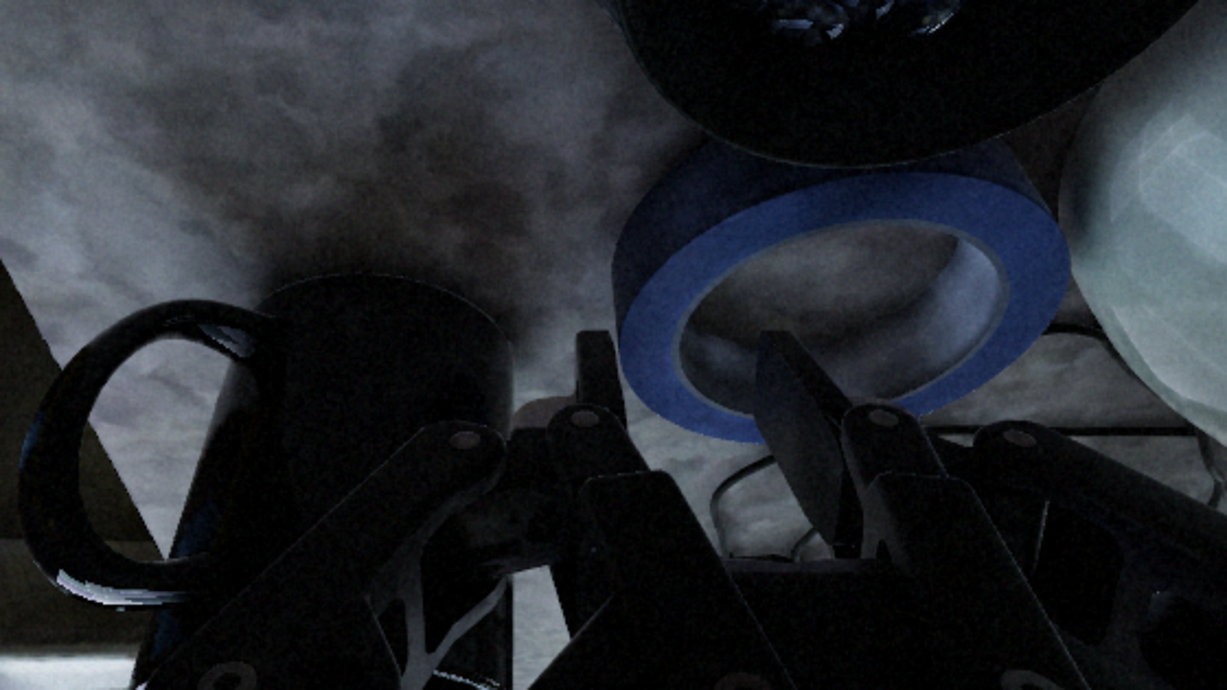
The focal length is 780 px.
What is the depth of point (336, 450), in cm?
16.8
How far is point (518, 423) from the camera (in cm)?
13.1
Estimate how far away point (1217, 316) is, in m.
0.183
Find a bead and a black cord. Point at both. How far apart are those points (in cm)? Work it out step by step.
Bead: pixel (805, 16), depth ~ 13.1 cm
Black cord: pixel (1214, 474), depth ~ 29.9 cm
Gap across the image ~ 24.5 cm
Depth gap = 29.9 - 13.1 = 16.8 cm
Total distance = sqrt(gap across the image**2 + depth gap**2) = sqrt(24.5**2 + 16.8**2) = 29.7 cm
